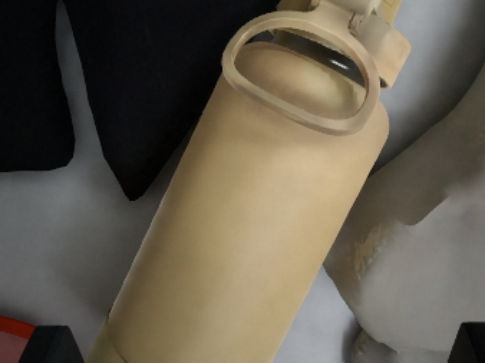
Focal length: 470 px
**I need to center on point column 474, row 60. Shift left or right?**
Right, that's it.

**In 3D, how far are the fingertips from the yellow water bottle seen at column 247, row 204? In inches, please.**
3.4 in from the fingertips.

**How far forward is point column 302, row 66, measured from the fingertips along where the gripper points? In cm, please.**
Close to 10.9 cm.

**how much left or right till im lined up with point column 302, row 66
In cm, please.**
Roughly 1.4 cm right.

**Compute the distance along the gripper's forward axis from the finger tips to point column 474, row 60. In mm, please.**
About 187 mm along the axis.

